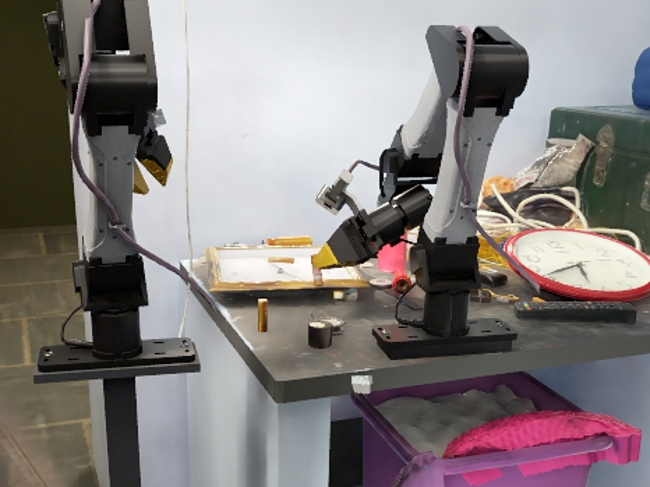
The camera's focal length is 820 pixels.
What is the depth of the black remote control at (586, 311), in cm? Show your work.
Physical span ≈ 18.5 cm
Opposite edges: (513, 309), (636, 313)
Span in the image = √((636 - 513)² + (313 - 309)²) = 123 px
Depth = focal length × physical span / span in the image = 820 × 18.5 / 123 = 123.3 cm
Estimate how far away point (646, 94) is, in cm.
164.6
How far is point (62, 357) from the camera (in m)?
1.056
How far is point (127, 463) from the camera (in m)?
1.114
